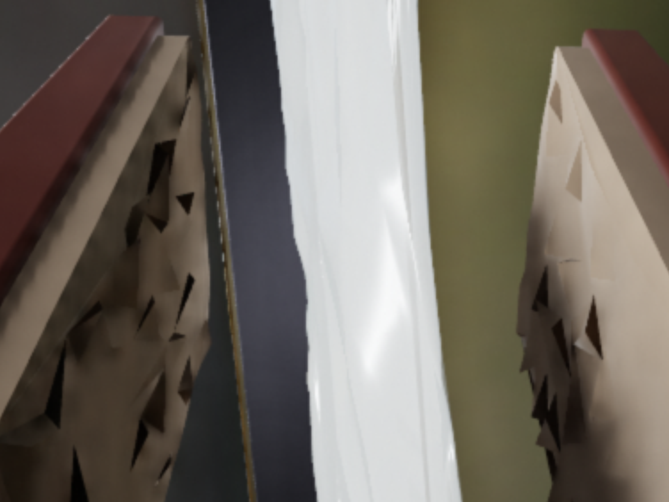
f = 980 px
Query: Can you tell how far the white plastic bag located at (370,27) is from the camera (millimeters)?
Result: 80mm.
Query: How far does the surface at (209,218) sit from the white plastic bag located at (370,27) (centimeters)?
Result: 17.2cm.
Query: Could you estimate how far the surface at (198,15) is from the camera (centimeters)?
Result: 24.1cm.
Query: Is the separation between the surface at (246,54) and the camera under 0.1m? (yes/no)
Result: No.
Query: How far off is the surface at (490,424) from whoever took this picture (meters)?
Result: 0.095m.
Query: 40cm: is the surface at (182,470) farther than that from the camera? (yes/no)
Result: No.
